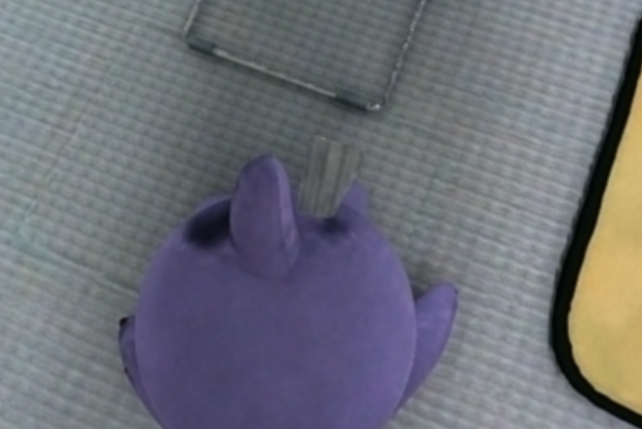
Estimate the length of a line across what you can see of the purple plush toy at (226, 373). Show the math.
Actual size ~ 12.6 cm
Endpoints: (118, 343), (387, 420)
Apparent size = sqrt((387 - 118)**2 + (420 - 343)**2) = 280 px
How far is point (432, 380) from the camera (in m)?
0.18
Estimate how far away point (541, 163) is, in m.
0.21
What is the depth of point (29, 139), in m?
0.21
